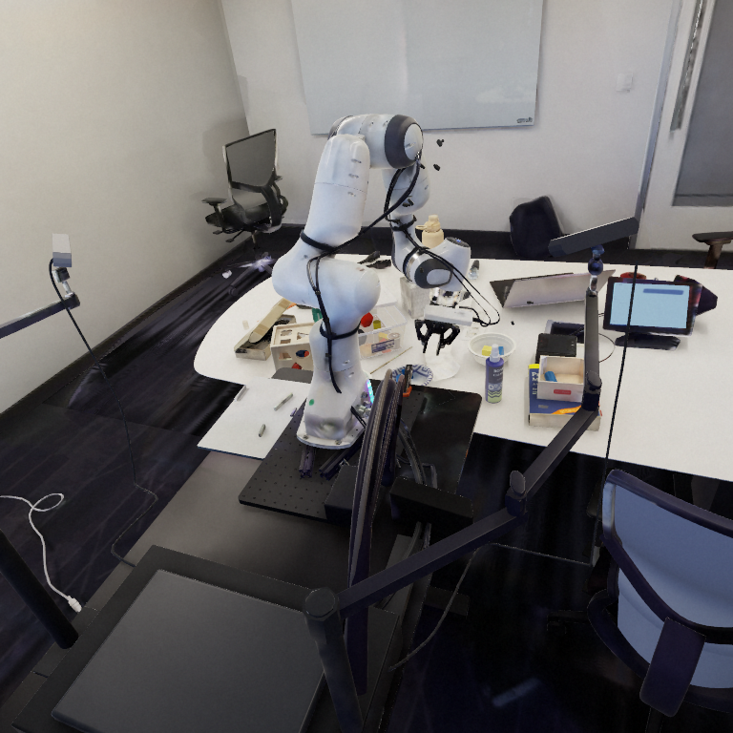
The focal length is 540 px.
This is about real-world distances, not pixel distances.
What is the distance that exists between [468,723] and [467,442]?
0.922m

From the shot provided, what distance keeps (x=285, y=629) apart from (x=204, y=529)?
385 mm

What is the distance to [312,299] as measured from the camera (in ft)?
3.611

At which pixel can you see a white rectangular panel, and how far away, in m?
(262, 406), 1.436 m

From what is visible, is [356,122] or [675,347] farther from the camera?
[675,347]

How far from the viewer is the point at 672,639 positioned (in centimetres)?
118.2

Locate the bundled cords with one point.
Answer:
(374, 501)

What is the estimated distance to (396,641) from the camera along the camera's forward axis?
0.833 metres

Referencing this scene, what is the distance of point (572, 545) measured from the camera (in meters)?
2.023

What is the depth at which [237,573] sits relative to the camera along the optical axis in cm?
92.3

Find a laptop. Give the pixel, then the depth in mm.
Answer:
[550,293], 1944 mm

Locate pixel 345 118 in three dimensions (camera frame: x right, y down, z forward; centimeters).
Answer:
(-4.4, -53.4, 115.7)

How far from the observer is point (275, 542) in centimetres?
107.7

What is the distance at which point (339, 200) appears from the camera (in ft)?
3.465

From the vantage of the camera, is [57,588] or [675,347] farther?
[57,588]

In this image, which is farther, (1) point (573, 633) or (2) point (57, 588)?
(2) point (57, 588)

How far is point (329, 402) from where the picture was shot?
47.22 inches

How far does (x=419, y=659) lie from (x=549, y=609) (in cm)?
47.6

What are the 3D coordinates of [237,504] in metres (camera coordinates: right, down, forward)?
(-0.282, 0.301, 1.170)

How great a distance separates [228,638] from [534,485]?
20.34 inches
